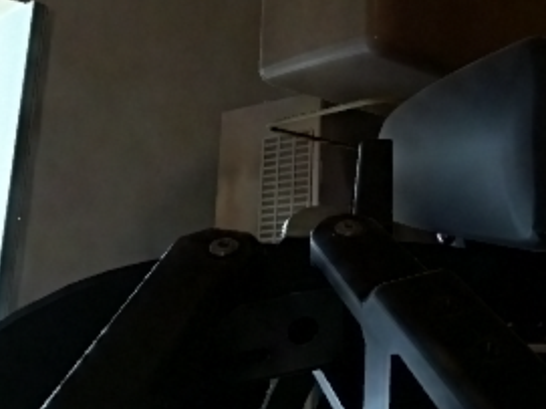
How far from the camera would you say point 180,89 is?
625mm

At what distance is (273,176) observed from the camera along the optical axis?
1.937 ft

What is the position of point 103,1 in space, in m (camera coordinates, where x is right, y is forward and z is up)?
(-0.125, 0.584, 0.153)

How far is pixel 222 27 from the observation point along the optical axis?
656 millimetres

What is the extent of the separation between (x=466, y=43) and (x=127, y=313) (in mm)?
392

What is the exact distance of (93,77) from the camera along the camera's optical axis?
57.6 cm

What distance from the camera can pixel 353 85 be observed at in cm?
47.0

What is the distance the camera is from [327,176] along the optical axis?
560 mm

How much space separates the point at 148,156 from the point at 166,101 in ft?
0.152

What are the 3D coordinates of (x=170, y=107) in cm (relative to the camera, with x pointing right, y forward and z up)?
(-7.9, 61.8, 7.8)

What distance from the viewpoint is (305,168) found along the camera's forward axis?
1.855 ft

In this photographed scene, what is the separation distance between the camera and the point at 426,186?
238 mm

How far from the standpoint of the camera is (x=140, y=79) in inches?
23.68

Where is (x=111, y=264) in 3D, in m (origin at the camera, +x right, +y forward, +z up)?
(-0.111, 0.580, -0.040)
